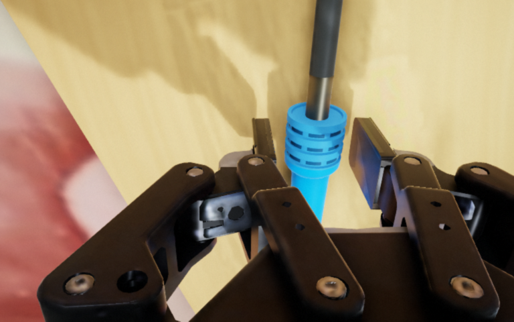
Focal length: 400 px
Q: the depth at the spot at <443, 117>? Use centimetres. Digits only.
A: 17.8
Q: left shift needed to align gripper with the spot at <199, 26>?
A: Yes.
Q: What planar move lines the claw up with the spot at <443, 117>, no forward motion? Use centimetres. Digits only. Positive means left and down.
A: [-6.0, -0.6]
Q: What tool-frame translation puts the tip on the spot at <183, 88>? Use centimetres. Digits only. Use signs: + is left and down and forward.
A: [+5.3, -2.0, +0.9]
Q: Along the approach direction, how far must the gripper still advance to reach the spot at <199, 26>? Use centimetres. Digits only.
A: 0.9
